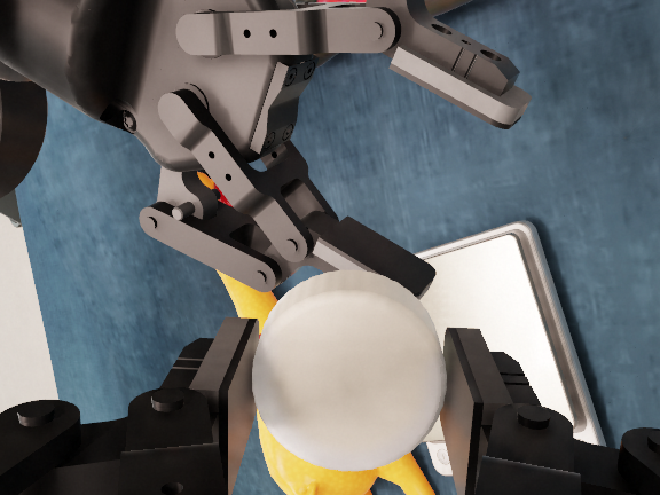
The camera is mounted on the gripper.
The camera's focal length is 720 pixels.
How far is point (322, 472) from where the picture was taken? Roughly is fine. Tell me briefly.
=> It's roughly 41 centimeters from the lens.
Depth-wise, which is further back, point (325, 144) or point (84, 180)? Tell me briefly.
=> Point (84, 180) is the farther one.
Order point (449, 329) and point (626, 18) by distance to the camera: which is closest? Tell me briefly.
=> Pretty sure it's point (449, 329).
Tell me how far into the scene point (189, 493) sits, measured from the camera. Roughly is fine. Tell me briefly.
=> Point (189, 493) sits about 8 centimeters away.
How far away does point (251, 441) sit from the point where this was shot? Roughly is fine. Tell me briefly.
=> Looks like 54 centimeters.
